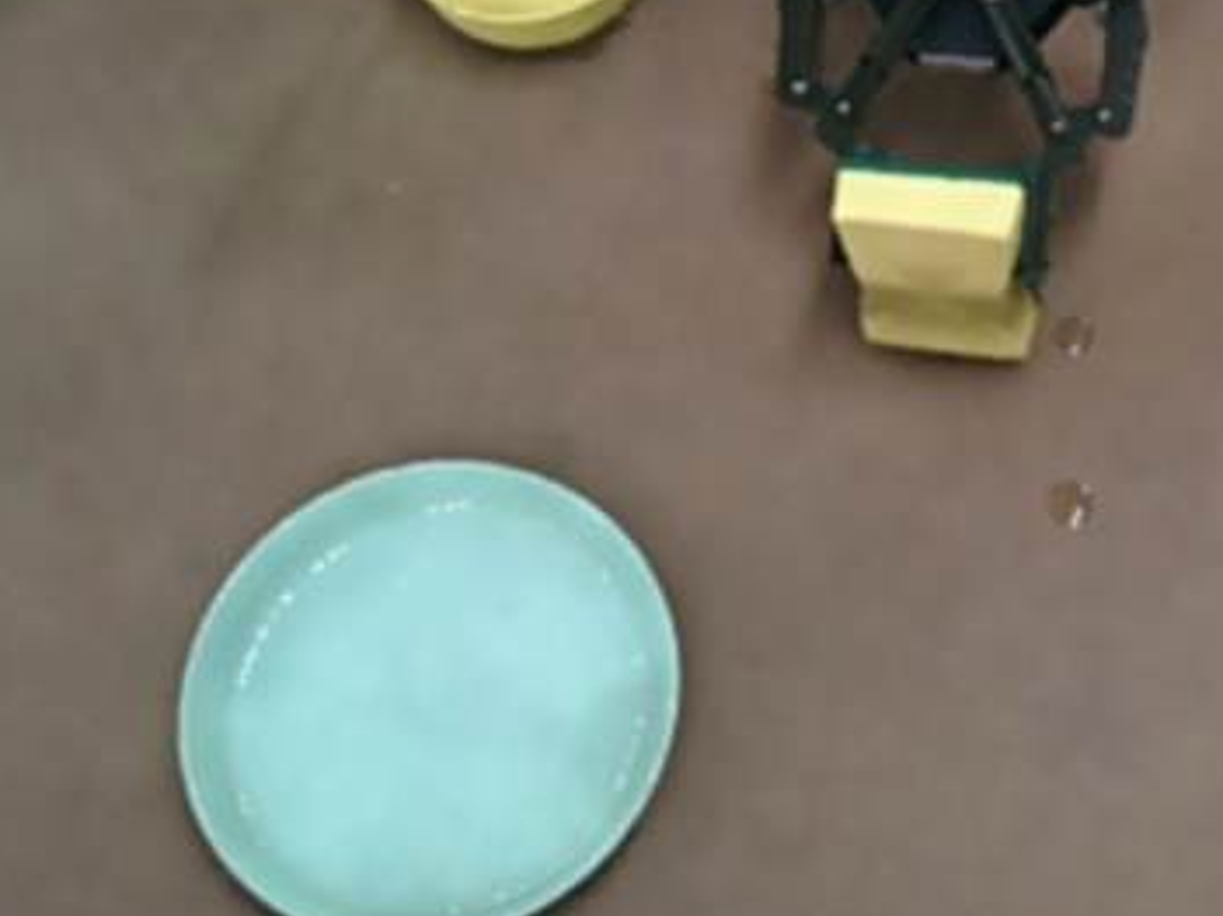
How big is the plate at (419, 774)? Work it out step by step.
Actual size ~ 18.4 cm
Edge pixels: (247, 884), (609, 522)
Size in pixels = sqrt((609 - 247)**2 + (884 - 522)**2) = 512 px
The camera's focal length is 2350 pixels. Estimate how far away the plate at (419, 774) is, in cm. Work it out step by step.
Distance from the camera = focal length * actual size / size in pixels = 2350 * 18.4 / 512 = 84.5 cm
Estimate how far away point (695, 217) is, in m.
0.991
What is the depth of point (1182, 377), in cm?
94.6
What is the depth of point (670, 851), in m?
0.860
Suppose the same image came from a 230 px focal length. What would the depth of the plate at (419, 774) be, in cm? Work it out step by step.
Distance from the camera = focal length * actual size / size in pixels = 230 * 18.4 / 512 = 8.3 cm
